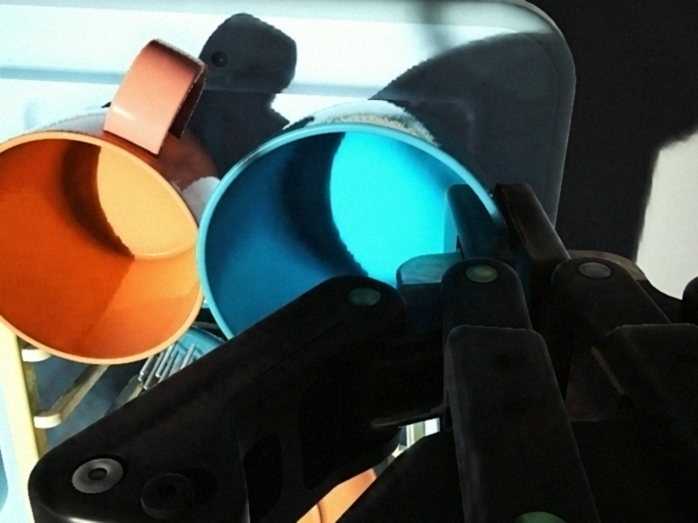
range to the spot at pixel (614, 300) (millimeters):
120
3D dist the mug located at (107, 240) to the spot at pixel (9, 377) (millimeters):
59
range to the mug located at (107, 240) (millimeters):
231
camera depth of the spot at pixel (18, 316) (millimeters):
202
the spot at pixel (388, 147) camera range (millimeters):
183
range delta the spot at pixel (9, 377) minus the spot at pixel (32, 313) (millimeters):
49
